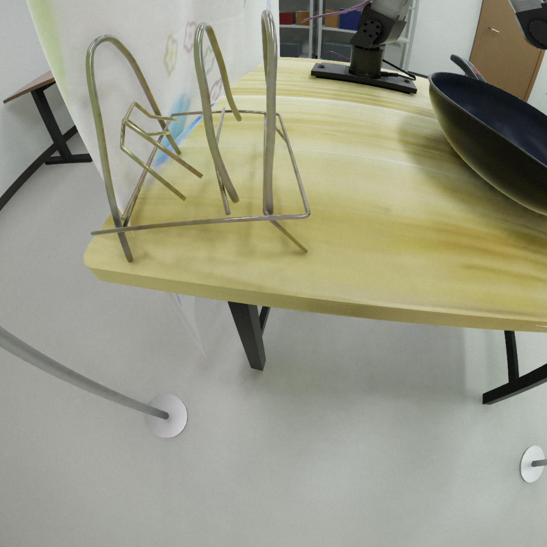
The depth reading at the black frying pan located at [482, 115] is 34 cm.
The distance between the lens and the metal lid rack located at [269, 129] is 16 cm.
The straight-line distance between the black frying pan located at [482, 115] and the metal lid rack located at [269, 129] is 45 cm.
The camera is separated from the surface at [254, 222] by 24 cm.
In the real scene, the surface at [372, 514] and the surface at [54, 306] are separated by 148 cm, point to point.
